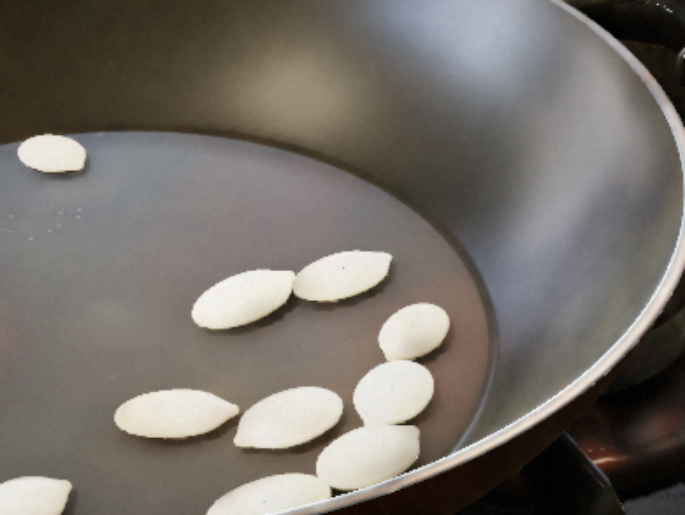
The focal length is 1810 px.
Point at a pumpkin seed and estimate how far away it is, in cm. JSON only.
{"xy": [165, 417], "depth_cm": 30.4}
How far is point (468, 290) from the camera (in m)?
0.336
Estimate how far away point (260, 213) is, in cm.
35.9
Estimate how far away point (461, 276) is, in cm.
34.0
